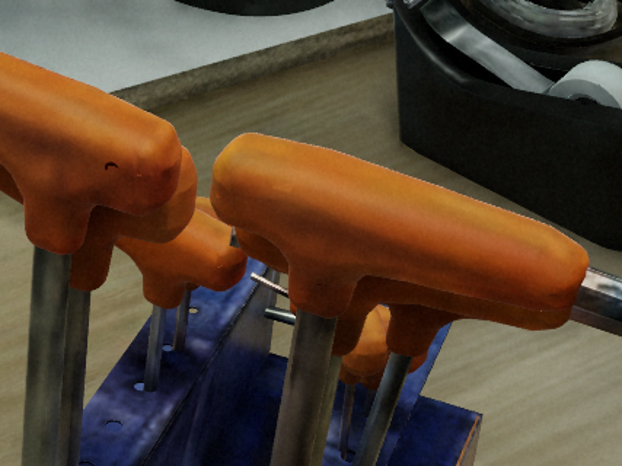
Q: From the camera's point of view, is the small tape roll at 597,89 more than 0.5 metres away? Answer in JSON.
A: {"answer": true}
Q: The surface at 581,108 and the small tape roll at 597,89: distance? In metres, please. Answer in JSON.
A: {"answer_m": 0.011}
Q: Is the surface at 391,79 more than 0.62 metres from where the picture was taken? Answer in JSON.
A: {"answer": true}
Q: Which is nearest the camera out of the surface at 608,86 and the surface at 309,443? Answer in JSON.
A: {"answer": "surface at 309,443"}
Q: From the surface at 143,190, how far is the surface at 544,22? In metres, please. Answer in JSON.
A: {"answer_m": 0.551}
